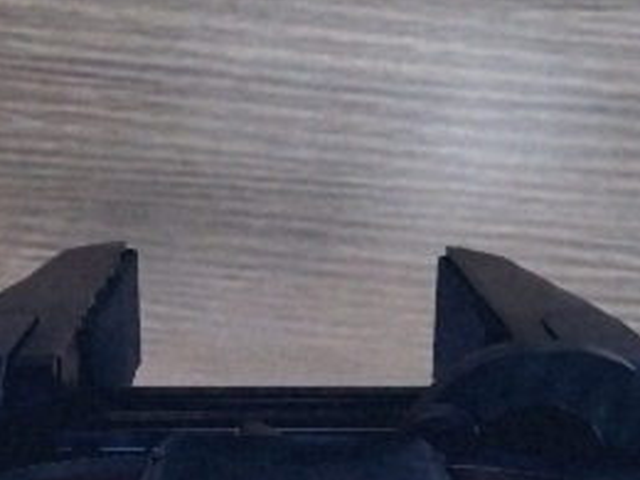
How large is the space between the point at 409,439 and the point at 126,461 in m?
0.03

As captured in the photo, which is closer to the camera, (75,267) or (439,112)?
(75,267)

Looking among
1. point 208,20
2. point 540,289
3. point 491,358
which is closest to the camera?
point 491,358

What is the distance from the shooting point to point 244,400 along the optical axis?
101mm

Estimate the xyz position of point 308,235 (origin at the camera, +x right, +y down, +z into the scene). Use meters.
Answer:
(-0.003, -0.001, 0.220)

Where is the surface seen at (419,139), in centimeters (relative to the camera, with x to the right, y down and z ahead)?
(2.6, -2.7, 21.5)

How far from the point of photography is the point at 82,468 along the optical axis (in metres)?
0.08

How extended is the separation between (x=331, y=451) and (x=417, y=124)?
149 millimetres

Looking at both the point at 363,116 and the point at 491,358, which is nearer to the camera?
the point at 491,358

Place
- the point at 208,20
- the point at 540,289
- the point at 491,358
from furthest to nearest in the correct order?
1. the point at 208,20
2. the point at 540,289
3. the point at 491,358

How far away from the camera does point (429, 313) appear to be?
0.23m

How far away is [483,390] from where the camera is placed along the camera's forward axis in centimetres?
8.5

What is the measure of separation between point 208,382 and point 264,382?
16 millimetres

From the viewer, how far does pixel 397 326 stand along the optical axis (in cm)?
22.6

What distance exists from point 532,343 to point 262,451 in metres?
0.03

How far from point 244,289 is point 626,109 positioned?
4.41 inches

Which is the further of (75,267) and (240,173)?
(240,173)

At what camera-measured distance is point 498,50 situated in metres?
0.21

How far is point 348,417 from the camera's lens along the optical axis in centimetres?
9.7

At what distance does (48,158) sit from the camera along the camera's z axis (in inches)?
8.39

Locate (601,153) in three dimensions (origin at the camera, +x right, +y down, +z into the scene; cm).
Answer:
(7.4, -2.3, 21.7)

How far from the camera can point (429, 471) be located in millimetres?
74

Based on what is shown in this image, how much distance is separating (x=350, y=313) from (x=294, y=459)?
150 mm
